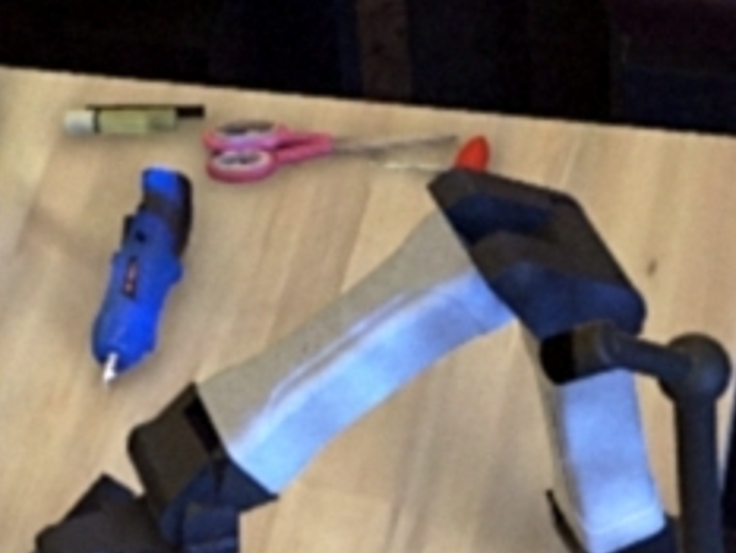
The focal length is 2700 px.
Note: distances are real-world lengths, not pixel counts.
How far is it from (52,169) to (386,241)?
0.980ft

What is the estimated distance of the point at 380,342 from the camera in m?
1.550

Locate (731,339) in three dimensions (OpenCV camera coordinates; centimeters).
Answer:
(27.7, 4.8, 207.0)

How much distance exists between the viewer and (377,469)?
2002 mm

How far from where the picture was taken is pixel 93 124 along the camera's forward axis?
226.8 centimetres

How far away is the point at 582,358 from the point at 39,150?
3.381 feet

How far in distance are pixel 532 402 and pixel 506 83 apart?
986 mm

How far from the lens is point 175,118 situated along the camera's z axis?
7.441 ft

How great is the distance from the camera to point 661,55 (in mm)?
2575

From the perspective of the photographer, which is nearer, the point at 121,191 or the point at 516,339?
the point at 516,339

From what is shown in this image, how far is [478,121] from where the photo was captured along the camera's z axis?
2.261 metres

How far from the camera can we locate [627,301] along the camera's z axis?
157.4cm

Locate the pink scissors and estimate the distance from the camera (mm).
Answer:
[251, 140], 2243 mm

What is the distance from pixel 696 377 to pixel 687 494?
0.328 feet

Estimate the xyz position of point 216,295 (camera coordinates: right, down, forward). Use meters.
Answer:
(-0.120, 0.015, 2.139)

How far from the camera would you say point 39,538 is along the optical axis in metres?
1.605
